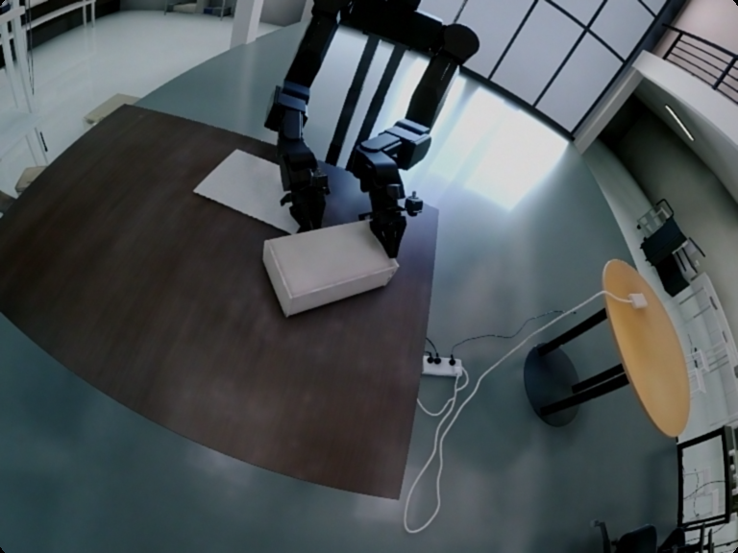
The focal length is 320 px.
From this vantage point, how far off is the surface at (412, 306)?
A. 18 cm B. 9 cm C. 72 cm D. 36 cm
Answer: C.
the depth at the white drawer box at (360, 255)?
A. 66 cm B. 44 cm
Answer: A.
how far away is the white power strip at (443, 365) from the camera in this shot
A. 73 cm B. 149 cm C. 36 cm D. 18 cm
Answer: B.
Estimate how far from the lens the surface at (436, 36) is.
A. 103 cm B. 72 cm
Answer: B.
Which is the closer of the two, the surface at (257, 349) or the surface at (316, 150)?
A. the surface at (316, 150) B. the surface at (257, 349)
Answer: B.
How much depth separates the surface at (324, 428) from the surface at (573, 493)?
A. 328 cm B. 671 cm C. 160 cm D. 78 cm
Answer: D.
Estimate the camera's range to the surface at (159, 331).
A. 24 cm B. 50 cm C. 103 cm
Answer: B.
Between the white drawer box at (360, 255) and the white power strip at (443, 365), how far is it?
A. 64 cm B. 103 cm C. 40 cm
Answer: B.
